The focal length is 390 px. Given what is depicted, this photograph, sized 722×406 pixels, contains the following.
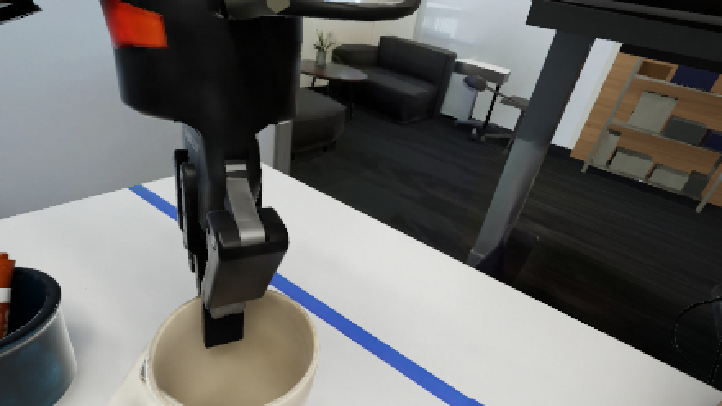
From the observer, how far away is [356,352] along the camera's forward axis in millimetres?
420

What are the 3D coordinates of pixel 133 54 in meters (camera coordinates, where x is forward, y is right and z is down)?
(0.144, -0.081, -0.052)

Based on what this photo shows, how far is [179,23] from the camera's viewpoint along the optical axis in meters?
0.137

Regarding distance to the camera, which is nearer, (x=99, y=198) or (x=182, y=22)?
(x=182, y=22)

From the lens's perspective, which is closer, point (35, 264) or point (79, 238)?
point (35, 264)

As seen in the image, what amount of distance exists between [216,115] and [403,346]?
36.9cm

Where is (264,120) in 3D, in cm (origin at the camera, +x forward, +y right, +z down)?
(16.0, -3.9, -3.2)

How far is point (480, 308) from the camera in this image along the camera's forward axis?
524mm

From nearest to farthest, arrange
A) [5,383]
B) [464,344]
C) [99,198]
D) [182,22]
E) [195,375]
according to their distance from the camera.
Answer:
1. [182,22]
2. [195,375]
3. [5,383]
4. [464,344]
5. [99,198]

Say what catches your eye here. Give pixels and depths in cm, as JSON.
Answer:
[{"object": "dark mug", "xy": [35, 367], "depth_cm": 29.0}, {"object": "cup", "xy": [248, 403], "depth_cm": 24.9}]

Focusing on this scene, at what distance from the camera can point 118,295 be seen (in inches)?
17.28

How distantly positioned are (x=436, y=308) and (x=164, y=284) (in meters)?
0.345

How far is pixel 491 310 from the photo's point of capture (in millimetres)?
525

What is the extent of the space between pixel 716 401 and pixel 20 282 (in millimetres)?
747

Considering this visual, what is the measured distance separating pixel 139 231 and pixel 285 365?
421mm

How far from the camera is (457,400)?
38.6 centimetres

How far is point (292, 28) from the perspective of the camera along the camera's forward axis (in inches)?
6.30

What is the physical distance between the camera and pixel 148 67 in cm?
14.3
